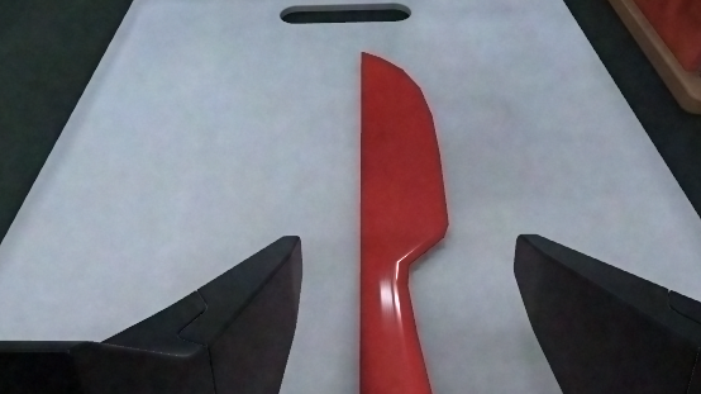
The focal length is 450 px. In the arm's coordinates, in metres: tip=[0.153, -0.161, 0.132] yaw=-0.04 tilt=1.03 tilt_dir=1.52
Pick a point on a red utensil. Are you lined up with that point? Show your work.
Red utensil: at (410, 141)
Going straight down, the gripper lands at: (392, 334)
Error right in the picture ≈ 0.013 m
Error up in the picture ≈ 0.088 m
Picture right, in the arm's axes = (cos(yaw), sin(yaw)) = (cos(-0.04), sin(-0.04)) = (0.999, -0.040)
Picture up, in the arm's axes = (-sin(yaw), cos(yaw)) = (0.040, 0.999)
Move = error right * picture right + error up * picture up = 0.013 * (0.999, -0.040) + 0.088 * (0.040, 0.999) = (0.017, 0.087) m
Target = tip + move = (0.153, -0.161) + (0.017, 0.087) = (0.170, -0.074) m
Distance to move = sqrt(0.017^2 + 0.087^2) = 0.089 m
Lined up (within 0.02 m)? 0.089 >= 0.02, so no
